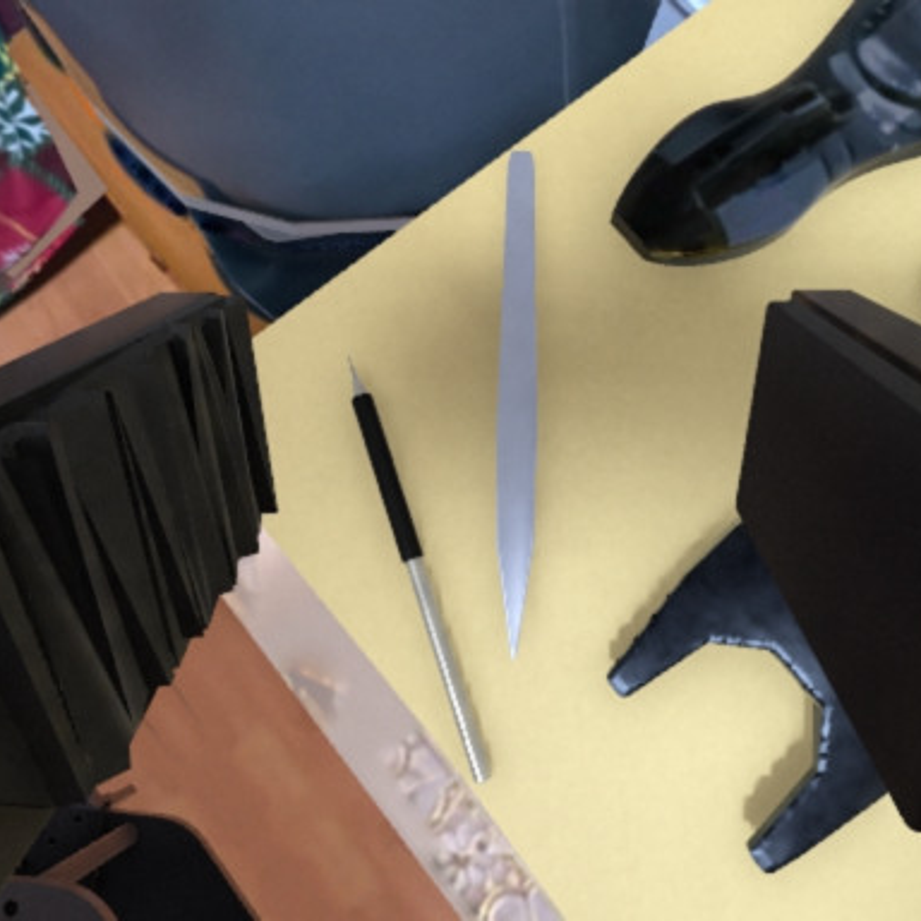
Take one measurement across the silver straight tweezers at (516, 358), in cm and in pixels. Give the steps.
Real size ≈ 15.1 cm
Endpoints: (516, 151), (516, 649)
Size in the image = 649 - 151 = 498 px
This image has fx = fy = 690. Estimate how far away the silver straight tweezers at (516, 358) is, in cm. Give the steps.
Depth = focal length * real size / size in the image = 690 * 15.1 / 498 = 20.9 cm
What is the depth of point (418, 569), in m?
0.190
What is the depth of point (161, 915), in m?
0.665
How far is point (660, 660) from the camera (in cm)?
17.6
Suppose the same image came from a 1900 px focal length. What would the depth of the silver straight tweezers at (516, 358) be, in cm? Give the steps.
Depth = focal length * real size / size in the image = 1900 * 15.1 / 498 = 57.6 cm
